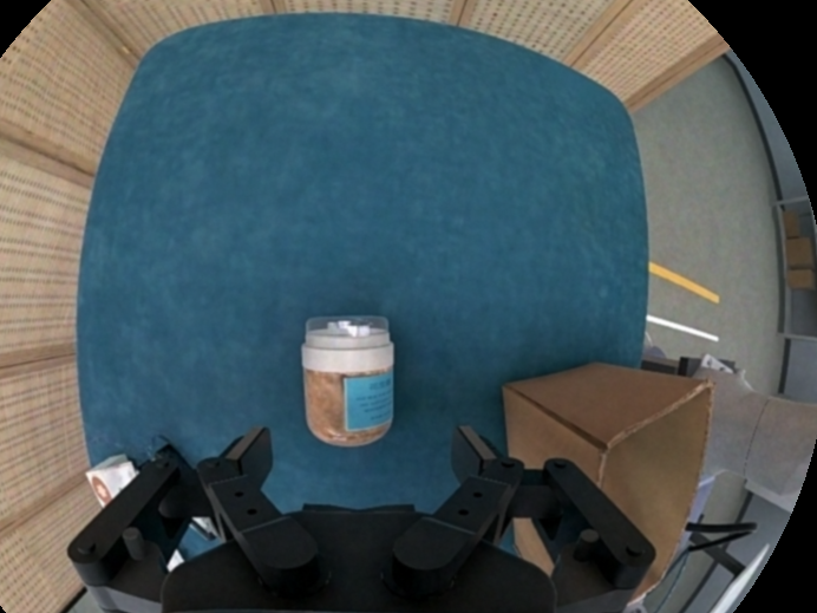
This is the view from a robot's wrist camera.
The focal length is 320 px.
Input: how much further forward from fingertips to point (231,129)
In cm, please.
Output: ~14.4cm.
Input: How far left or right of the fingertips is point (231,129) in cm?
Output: Left: 14.0cm.
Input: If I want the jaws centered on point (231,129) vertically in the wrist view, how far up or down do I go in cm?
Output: Up: 25.8cm.
